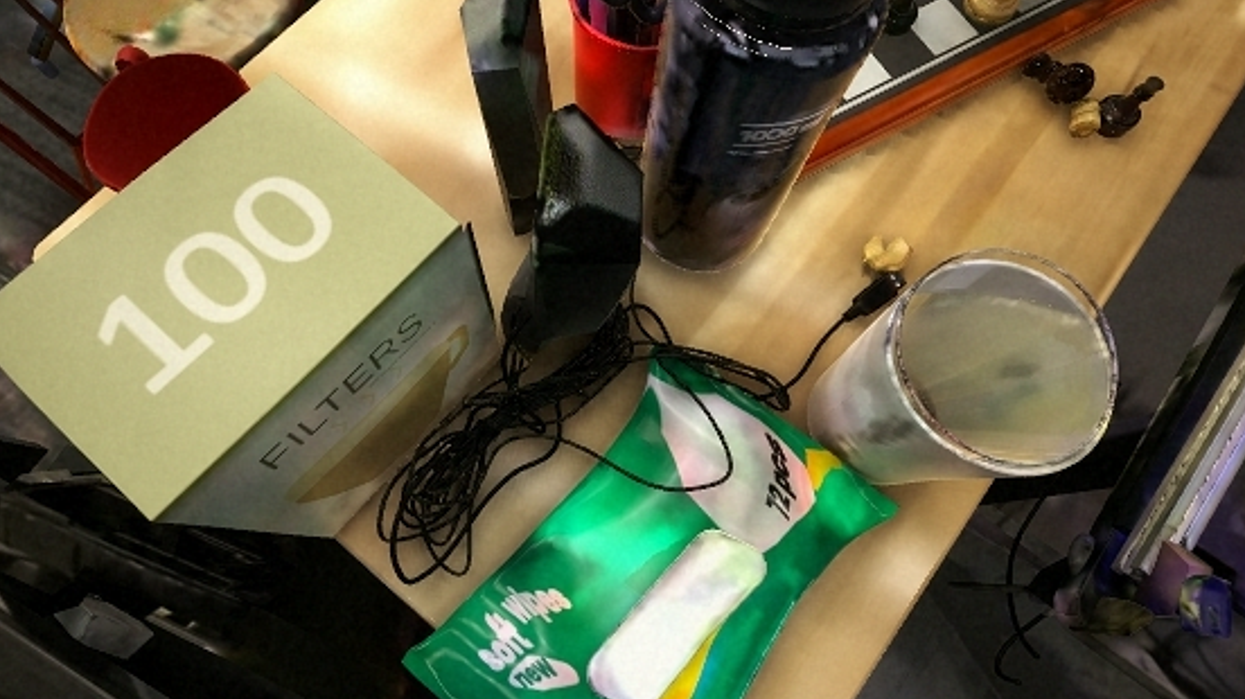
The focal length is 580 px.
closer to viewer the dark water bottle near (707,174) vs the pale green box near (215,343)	the pale green box
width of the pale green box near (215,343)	16 cm
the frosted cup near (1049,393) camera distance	28 cm
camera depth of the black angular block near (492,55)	24 cm
